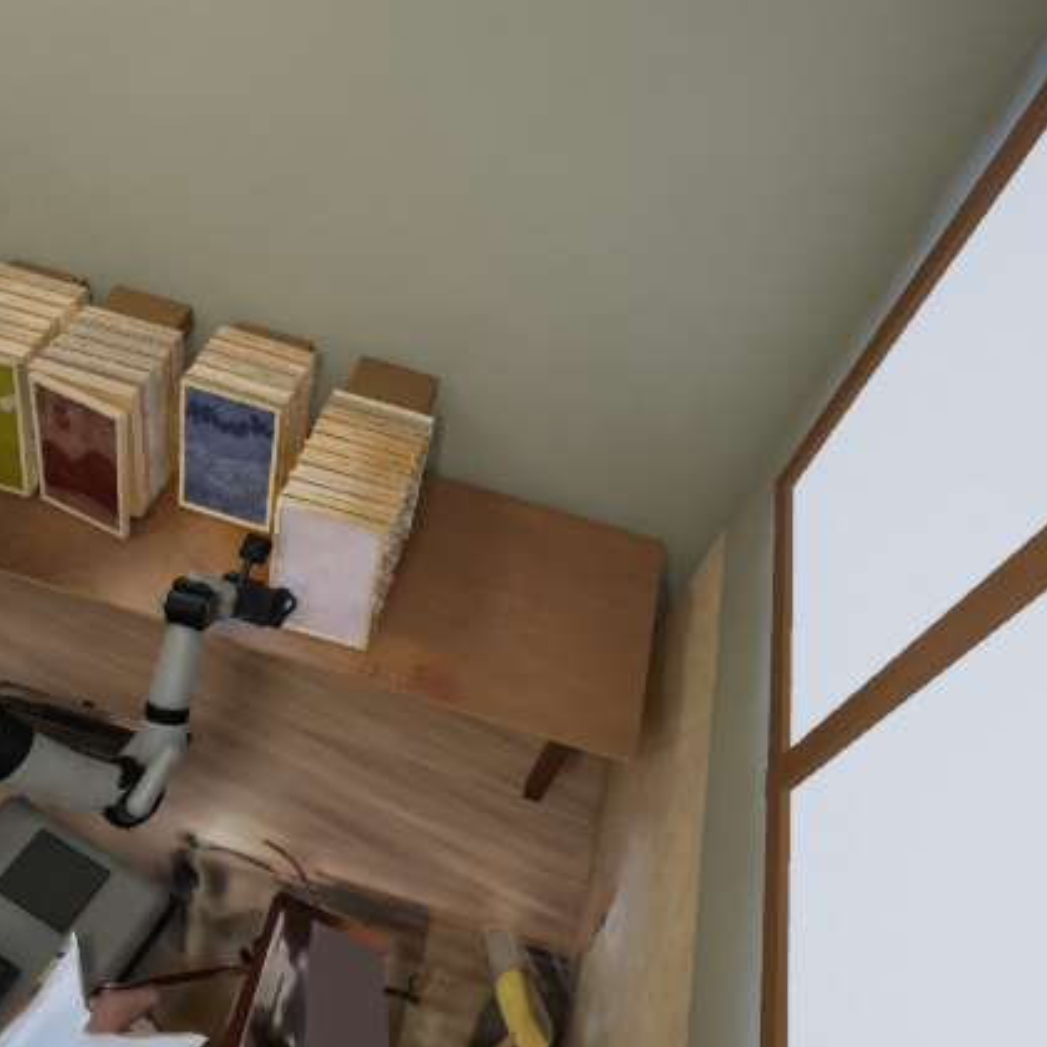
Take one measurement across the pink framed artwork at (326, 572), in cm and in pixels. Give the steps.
Physical span ≈ 20.8 cm
Edges: (271, 561), (378, 583)
Span in the image = √((378 − 271)² + (583 − 561)²) = 109 px
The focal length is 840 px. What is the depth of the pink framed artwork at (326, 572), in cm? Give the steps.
Depth = focal length × physical span ÷ span in the image = 840 × 20.8 ÷ 109 = 160.3 cm
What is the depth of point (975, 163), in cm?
114.4
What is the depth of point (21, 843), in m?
1.918
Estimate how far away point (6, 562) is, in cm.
168.2
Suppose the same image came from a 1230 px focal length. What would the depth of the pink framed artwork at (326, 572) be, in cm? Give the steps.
Depth = focal length × physical span ÷ span in the image = 1230 × 20.8 ÷ 109 = 234.7 cm
